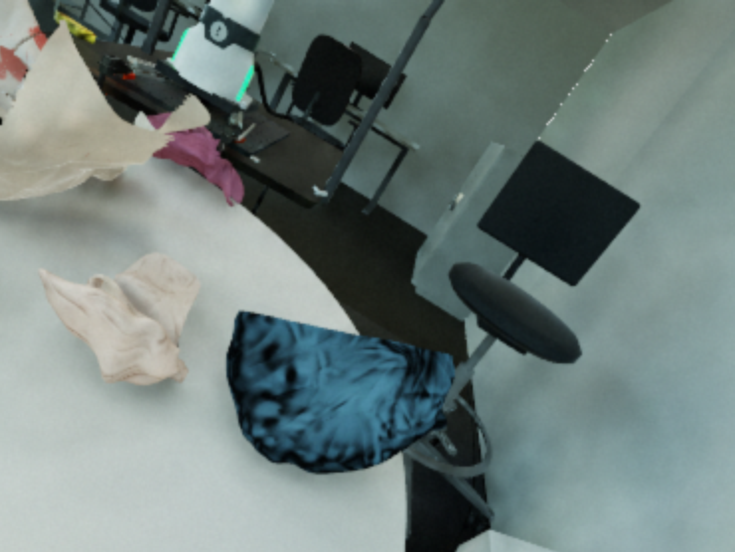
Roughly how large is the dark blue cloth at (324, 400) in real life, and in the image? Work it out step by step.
Physical span ~ 17.2 cm
Opposite edges: (228, 381), (446, 426)
Apparent span = sqrt((446 - 228)**2 + (426 - 381)**2) = 223 px
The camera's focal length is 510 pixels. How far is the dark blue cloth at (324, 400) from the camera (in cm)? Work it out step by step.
Depth = focal length * physical span / apparent span = 510 * 17.2 / 223 = 39.3 cm
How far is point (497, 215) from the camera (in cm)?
163.0
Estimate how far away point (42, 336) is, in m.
0.373
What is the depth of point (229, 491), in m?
0.345
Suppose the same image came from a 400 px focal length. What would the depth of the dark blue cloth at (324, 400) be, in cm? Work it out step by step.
Depth = focal length * physical span / apparent span = 400 * 17.2 / 223 = 30.9 cm
